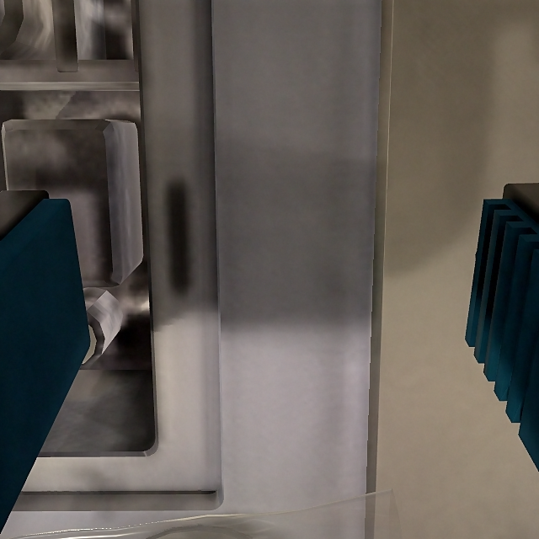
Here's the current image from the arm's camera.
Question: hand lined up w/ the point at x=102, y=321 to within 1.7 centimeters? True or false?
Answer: false

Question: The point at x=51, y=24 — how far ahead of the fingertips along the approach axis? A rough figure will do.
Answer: about 0.02 meters

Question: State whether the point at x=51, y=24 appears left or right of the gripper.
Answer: left

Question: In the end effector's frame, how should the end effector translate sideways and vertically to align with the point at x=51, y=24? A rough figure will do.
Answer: 0.03 meters left; 0.03 meters up

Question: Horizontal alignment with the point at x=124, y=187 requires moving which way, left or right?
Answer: left

